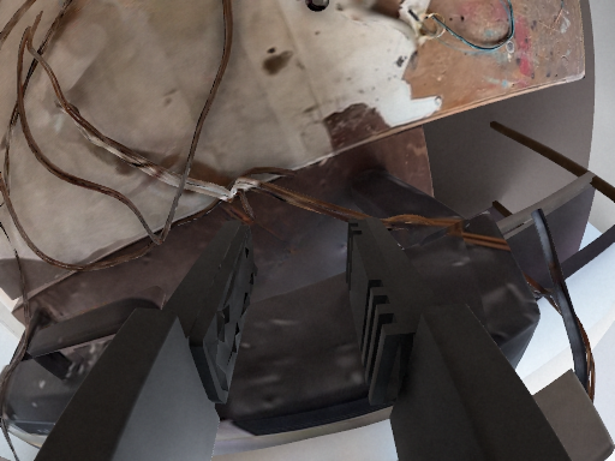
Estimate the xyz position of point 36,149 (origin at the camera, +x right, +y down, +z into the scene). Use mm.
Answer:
(-155, -46, 116)

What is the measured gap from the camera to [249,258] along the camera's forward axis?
0.064m

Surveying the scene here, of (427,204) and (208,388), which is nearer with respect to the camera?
(208,388)

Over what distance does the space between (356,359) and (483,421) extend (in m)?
0.091

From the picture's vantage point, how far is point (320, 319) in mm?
122

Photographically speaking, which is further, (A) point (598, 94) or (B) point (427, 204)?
(A) point (598, 94)

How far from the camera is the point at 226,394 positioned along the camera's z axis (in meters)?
0.040

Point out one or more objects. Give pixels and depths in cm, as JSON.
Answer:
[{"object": "dark cable", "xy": [565, 300], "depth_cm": 10.0}, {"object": "brown wires", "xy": [273, 190], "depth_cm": 15.7}]

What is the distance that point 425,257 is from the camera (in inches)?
5.03

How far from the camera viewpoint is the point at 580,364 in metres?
0.084

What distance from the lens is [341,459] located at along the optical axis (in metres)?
0.103

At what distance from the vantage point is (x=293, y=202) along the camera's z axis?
16.1 centimetres

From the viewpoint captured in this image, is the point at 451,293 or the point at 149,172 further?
the point at 149,172

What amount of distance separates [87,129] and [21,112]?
0.047 meters

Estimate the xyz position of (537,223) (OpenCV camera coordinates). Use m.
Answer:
(0.116, -0.003, 0.119)

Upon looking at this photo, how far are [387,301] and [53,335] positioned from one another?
17.4cm

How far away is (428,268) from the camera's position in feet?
0.402

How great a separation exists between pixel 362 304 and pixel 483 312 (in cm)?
7.5
